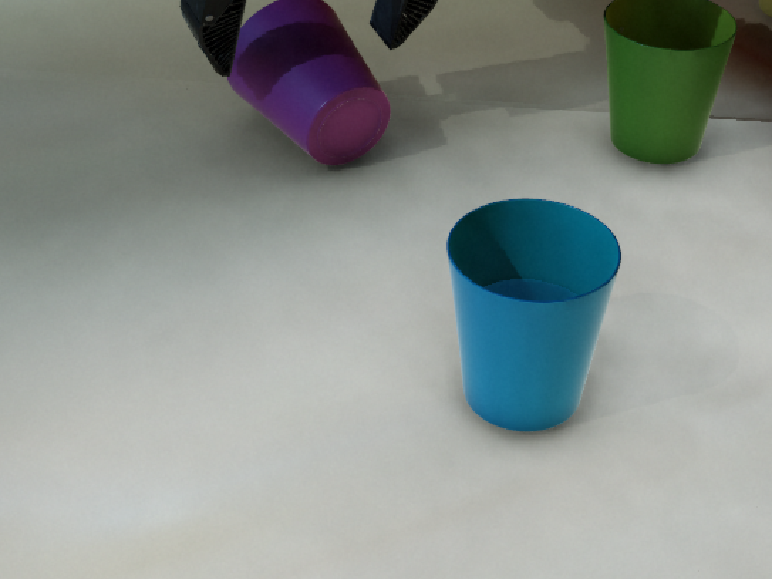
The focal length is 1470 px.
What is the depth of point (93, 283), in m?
0.723
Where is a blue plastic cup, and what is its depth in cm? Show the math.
Position in the image: (525, 337)
Edges: (484, 419), (548, 200)
Size in the image = √((548 − 484)² + (419 − 200)²) = 228 px
True size ≈ 10.0 cm
Depth = focal length × true size / size in the image = 1470 × 10.0 / 228 = 64.5 cm
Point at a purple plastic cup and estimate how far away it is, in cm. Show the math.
Position in the image: (326, 77)
Edges: (250, 17), (376, 143)
Size in the image = √((376 − 250)² + (143 − 17)²) = 178 px
True size ≈ 10.2 cm
Depth = focal length × true size / size in the image = 1470 × 10.2 / 178 = 84.2 cm
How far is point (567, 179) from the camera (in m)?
0.827
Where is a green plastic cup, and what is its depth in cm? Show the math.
Position in the image: (676, 46)
Edges: (607, 77), (721, 77)
Size in the image = 721 − 607 = 114 px
True size ≈ 6.4 cm
Depth = focal length × true size / size in the image = 1470 × 6.4 / 114 = 82.5 cm
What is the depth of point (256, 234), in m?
0.766
